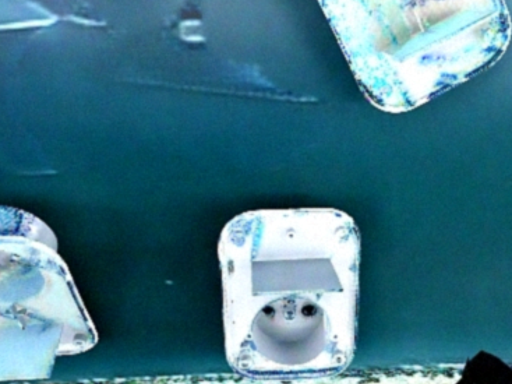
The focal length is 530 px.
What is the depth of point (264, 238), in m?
0.21
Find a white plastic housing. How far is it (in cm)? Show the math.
Position in the image: (307, 274)
Edge pixels: (221, 297), (359, 292)
Size in pixels = √((359 − 221)² + (297 − 292)²) = 138 px
Physical size ≈ 5.7 cm
Depth = focal length × physical size ÷ size in pixels = 530 × 5.7 ÷ 138 = 21.9 cm
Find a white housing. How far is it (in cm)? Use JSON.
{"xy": [456, 10], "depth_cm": 18.4}
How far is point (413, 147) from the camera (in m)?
0.22
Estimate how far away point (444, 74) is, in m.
0.19
